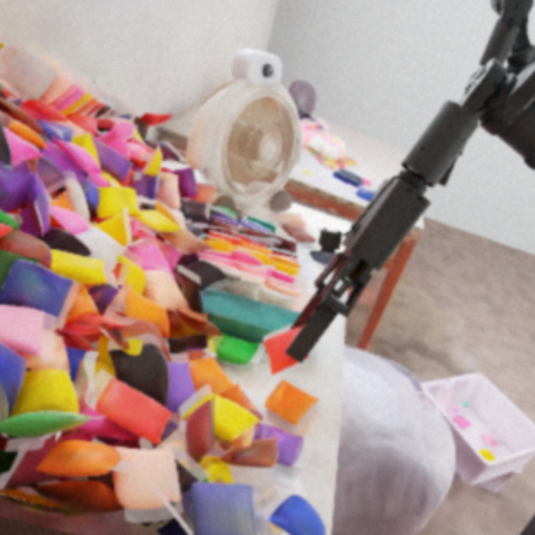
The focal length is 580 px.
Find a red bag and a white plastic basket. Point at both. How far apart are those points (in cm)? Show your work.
Red bag: at (279, 340), depth ≈ 69.1 cm
White plastic basket: at (497, 419), depth ≈ 188.7 cm
Difference in the image plane ≈ 63.9 cm
Depth difference = 188.7 - 69.1 = 119.6 cm
Distance = √(difference in the image plane² + depth difference²) = √(63.9² + 119.6²) = 135.6 cm
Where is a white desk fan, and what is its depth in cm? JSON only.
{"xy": [225, 151], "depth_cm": 99.1}
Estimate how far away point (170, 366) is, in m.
0.592
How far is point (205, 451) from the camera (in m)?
0.505
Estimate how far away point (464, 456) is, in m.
1.648
